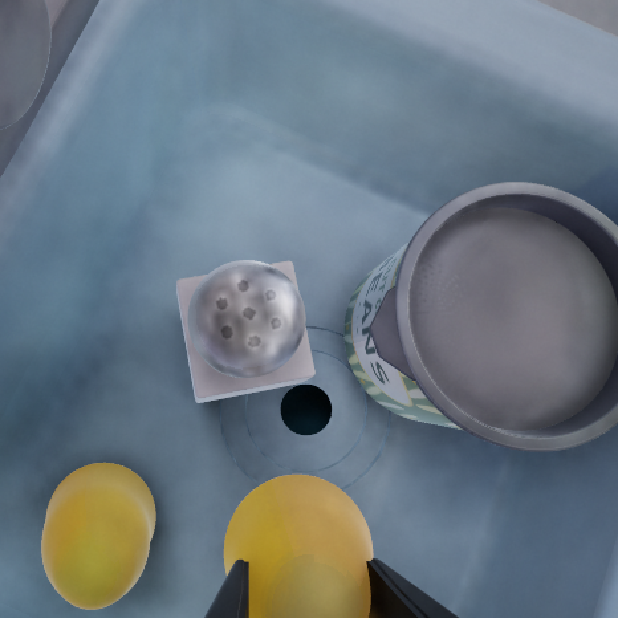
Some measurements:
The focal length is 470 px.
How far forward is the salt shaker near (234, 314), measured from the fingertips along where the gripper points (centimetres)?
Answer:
1.5 cm.
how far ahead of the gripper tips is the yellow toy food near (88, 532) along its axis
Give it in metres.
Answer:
0.012 m.
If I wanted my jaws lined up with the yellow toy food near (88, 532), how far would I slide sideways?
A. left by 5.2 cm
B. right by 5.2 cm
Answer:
A
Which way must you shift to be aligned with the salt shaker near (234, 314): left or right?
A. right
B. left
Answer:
B
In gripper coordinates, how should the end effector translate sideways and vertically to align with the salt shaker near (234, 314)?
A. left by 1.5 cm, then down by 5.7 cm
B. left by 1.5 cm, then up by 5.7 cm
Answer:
B
